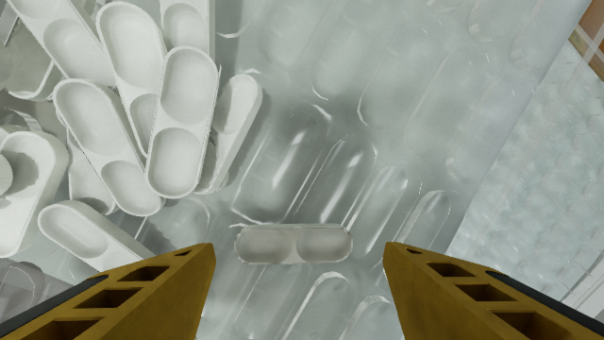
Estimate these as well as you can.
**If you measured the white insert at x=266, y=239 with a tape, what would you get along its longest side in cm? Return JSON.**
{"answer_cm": 6.4}

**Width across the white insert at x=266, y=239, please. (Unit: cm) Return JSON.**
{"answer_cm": 2.1}

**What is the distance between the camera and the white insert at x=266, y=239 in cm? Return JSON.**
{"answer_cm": 10.2}

